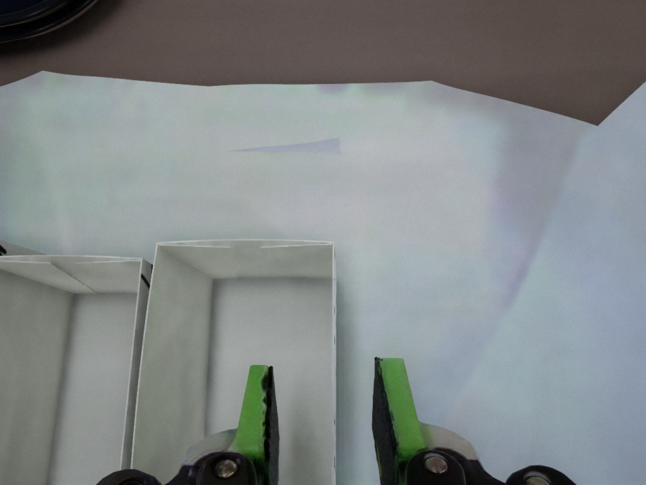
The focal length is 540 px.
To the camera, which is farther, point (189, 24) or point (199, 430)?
point (189, 24)

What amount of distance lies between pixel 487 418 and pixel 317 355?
0.065 m

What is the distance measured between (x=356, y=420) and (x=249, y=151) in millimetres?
106

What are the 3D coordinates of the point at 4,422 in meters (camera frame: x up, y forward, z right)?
(-0.057, 0.171, -0.102)

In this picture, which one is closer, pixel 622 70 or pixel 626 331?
pixel 626 331

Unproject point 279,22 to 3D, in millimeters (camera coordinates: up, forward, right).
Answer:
(102, 248, -20)

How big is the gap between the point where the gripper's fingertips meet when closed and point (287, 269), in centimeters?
5.0

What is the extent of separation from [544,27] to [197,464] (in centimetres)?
22.2

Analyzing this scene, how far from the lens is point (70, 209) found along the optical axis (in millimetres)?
207

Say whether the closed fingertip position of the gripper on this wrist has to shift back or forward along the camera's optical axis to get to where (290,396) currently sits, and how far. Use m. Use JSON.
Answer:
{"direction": "forward", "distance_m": 0.040}

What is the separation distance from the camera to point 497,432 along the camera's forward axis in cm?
19.1

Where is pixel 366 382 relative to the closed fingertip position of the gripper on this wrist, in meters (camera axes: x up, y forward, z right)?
(-0.010, 0.044, 0.014)

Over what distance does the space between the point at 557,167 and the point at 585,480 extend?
0.105 metres

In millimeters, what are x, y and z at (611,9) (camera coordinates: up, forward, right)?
(101, 233, 126)

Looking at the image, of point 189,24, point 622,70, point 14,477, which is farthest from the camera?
point 189,24

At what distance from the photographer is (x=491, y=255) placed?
20.1cm

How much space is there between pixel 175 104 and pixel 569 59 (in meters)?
0.166

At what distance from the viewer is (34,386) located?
186 mm

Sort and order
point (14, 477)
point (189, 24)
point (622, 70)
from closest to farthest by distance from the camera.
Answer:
point (14, 477), point (622, 70), point (189, 24)

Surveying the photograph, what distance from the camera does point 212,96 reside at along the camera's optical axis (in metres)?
0.193

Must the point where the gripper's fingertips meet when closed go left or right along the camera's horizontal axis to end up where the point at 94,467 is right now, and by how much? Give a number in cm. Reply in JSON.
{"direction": "left", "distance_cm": 8.4}

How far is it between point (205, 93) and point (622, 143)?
14.3 cm

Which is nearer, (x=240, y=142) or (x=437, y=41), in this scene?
(x=240, y=142)

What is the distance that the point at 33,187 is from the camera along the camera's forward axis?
0.670 ft

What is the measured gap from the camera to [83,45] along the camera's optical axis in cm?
25.5

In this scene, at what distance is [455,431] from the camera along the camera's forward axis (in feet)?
0.633

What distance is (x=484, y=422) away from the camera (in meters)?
0.193
